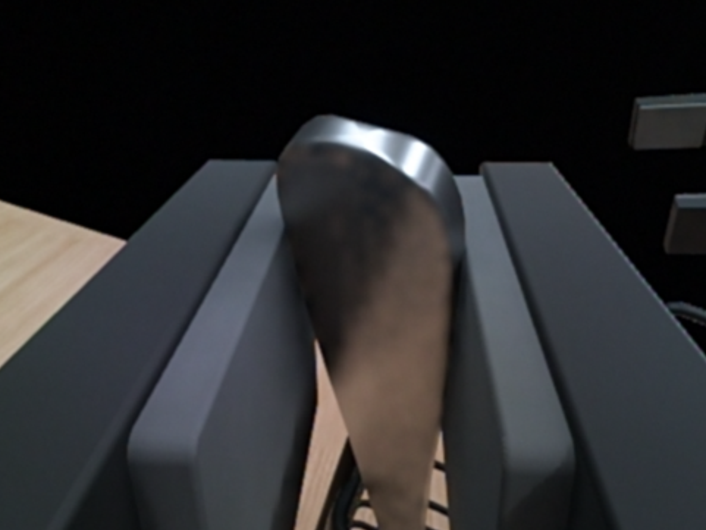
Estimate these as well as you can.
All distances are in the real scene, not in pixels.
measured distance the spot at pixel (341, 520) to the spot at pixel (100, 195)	121 cm
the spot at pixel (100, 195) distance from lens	119 cm
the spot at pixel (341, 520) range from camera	9 cm
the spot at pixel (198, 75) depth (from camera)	107 cm
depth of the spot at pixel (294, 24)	100 cm
